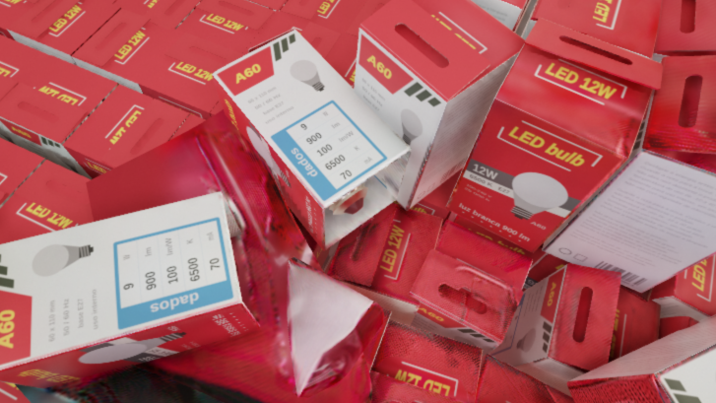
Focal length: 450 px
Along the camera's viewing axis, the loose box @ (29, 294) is 7.4 in out.
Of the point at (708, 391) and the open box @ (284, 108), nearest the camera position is the point at (708, 391).
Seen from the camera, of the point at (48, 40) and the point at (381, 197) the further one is the point at (48, 40).
